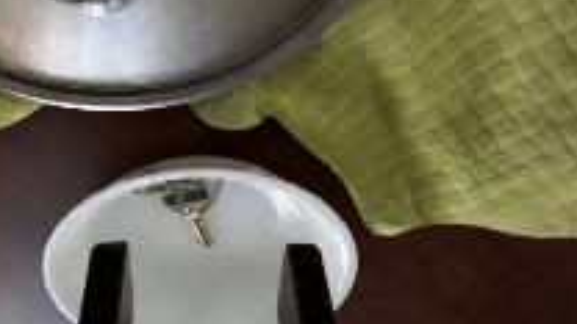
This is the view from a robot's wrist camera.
Q: Is the distance from the camera to point (364, 128) greater than the distance to point (20, 286)? Write 1 for yes and 0 for no.
A: 0
Q: Find the distance between the key at pixel (184, 198) and the camera. Measure in inches.
A: 12.2 in.
Q: Tell me if point (18, 275) is beyond 9 in from the camera. Write 1 for yes and 0 for no.
A: 1
Q: What's the camera depth reading for point (389, 15) in inches?
A: 9.7 in.
Q: What's the additional depth of point (506, 289) compared with point (42, 31) in inches?
A: 6.7 in.
Q: Estimate how far the key at pixel (184, 198) lies from point (364, 128) in the physical scene. Measure in inches.
A: 3.3 in.
